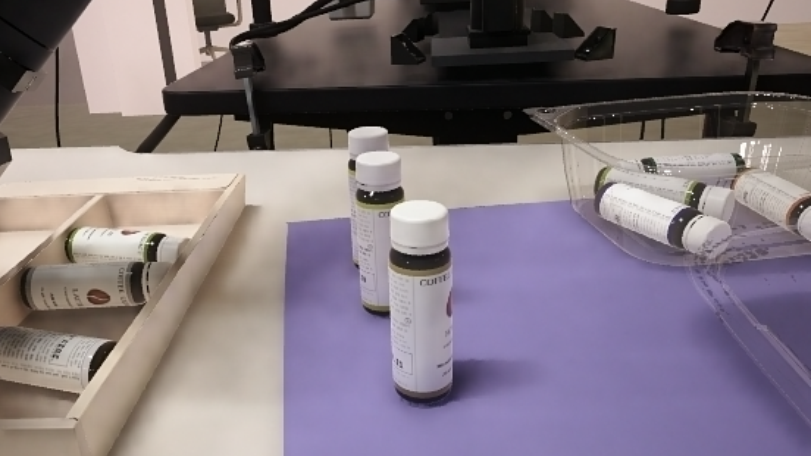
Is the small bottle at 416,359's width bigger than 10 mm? yes
